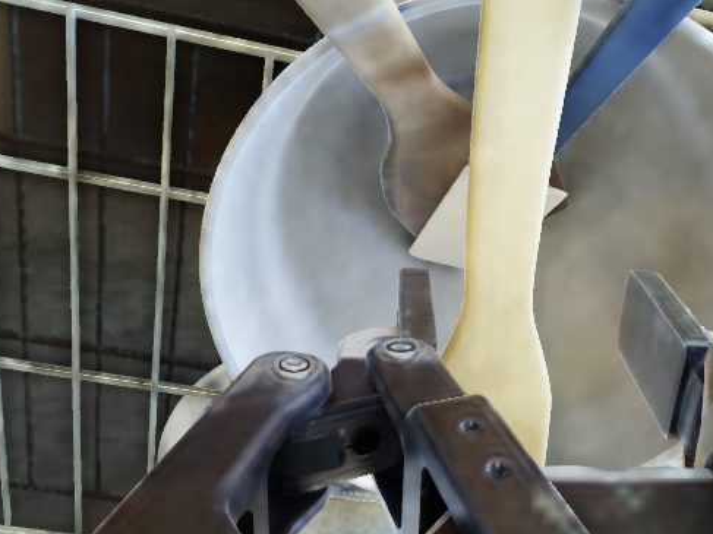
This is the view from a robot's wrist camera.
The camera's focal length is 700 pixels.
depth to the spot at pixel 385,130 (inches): 12.8
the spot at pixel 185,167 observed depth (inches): 14.5
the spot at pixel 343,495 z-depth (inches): 13.7
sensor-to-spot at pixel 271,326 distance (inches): 10.7
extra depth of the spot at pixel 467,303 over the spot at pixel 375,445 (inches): 4.1
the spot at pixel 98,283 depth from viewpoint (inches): 15.9
